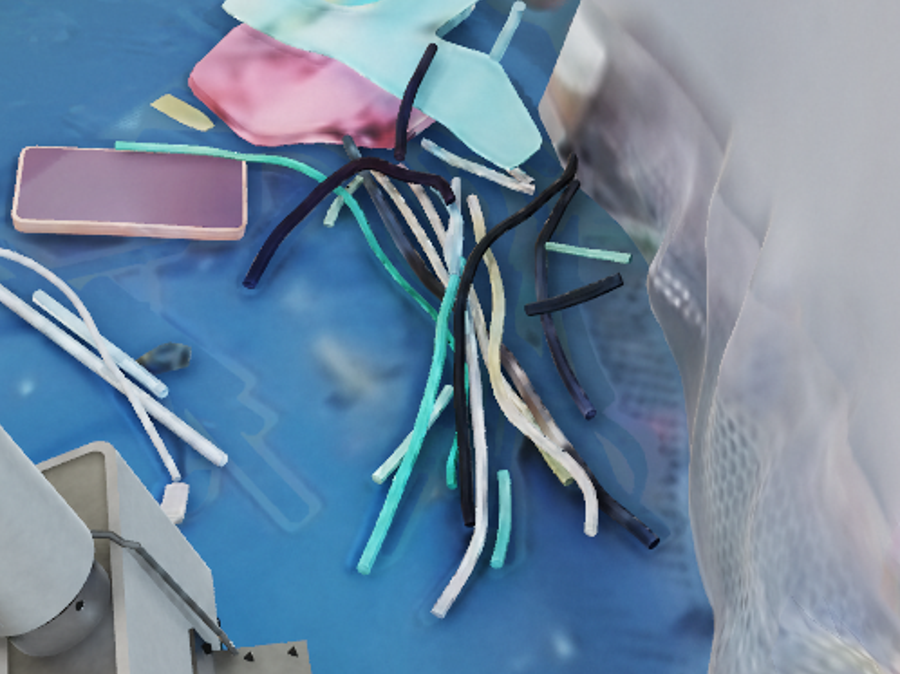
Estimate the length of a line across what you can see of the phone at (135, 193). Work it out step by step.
Physical span ≈ 13.3 cm
Edges: (14, 188), (245, 198)
Span in the image = √((245 - 14)² + (198 - 188)²) = 231 px
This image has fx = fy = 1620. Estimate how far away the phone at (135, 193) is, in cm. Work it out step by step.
Depth = focal length × physical span / span in the image = 1620 × 13.3 / 231 = 93.3 cm
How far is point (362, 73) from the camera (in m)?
1.057
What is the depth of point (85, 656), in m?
0.522
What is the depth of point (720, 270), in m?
0.827
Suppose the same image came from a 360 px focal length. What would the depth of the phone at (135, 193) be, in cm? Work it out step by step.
Depth = focal length × physical span / span in the image = 360 × 13.3 / 231 = 20.7 cm
